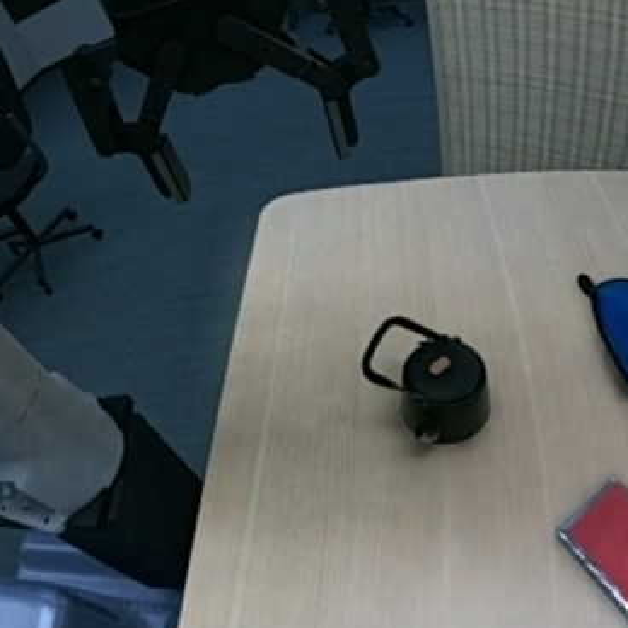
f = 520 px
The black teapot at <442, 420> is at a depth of 455 mm.
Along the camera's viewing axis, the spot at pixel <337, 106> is 251 mm out.
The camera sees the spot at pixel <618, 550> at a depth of 362 mm.
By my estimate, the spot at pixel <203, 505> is 491 mm from the camera.
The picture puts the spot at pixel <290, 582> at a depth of 420 mm.
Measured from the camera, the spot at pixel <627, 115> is 960 mm away.
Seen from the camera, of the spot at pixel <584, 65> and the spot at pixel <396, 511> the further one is the spot at pixel <584, 65>.
